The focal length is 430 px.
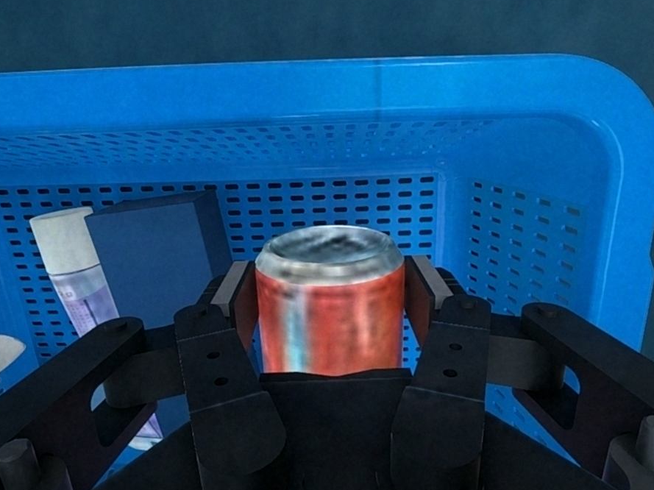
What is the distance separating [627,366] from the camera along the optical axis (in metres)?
0.08

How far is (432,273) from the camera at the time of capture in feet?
0.44

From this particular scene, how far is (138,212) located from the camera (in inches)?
8.23

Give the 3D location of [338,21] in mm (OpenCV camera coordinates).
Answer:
(6, -113, 219)

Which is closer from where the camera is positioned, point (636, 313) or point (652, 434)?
point (652, 434)

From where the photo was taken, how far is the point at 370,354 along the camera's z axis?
14.6 cm

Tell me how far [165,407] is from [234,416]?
20.5 centimetres

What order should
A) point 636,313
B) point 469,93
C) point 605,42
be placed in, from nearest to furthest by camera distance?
point 469,93
point 636,313
point 605,42

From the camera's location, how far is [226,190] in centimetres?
24.1

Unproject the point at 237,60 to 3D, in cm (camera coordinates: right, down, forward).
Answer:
(-4.6, -9.6, 22.6)

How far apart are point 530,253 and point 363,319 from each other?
0.09 metres

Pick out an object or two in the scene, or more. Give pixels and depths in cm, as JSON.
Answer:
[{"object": "blue basket", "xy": [526, 119], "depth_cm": 14.2}]

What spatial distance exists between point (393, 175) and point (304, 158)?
5.0 centimetres

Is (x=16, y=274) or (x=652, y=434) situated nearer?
(x=652, y=434)

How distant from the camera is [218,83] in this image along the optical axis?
0.13m

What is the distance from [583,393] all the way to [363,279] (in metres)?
0.07

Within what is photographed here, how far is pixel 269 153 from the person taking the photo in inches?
8.03

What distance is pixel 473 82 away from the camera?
4.99 inches
